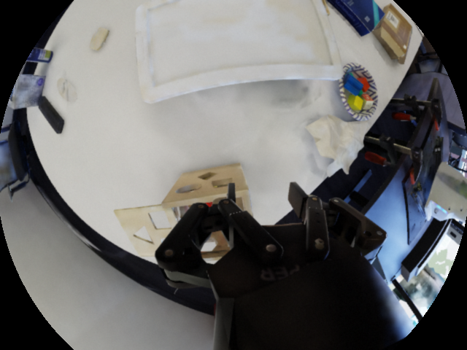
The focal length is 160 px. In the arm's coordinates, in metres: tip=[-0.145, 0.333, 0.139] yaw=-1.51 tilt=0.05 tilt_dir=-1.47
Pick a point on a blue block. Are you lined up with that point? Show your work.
Blue block: at (349, 82)
Spot straight below the gripper: (242, 150)
Gap right in the image ≈ 0.240 m
Gap up in the image ≈ 0.178 m
Image right, in the arm's axes = (cos(yaw), sin(yaw)) = (cos(-1.51), sin(-1.51)) = (0.061, -0.998)
Image up, in the arm's axes = (-sin(yaw), cos(yaw)) = (0.998, 0.061)
Move = gap right * image right + gap up * image up = 0.240 * (0.061, -0.998) + 0.178 * (0.998, 0.061) = (0.192, -0.229) m
Target = tip + move = (-0.145, 0.333) + (0.192, -0.229) = (0.047, 0.104) m
Distance to move = sqrt(0.192^2 + (-0.229)^2) = 0.299 m
Lined up (within 0.02 m)? 0.299 >= 0.02, so no
